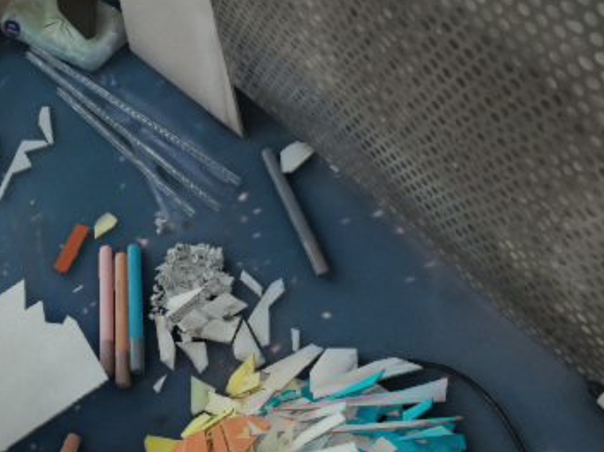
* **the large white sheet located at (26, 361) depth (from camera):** 73.3 cm
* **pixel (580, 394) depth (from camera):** 68.4 cm
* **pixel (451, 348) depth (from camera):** 71.6 cm
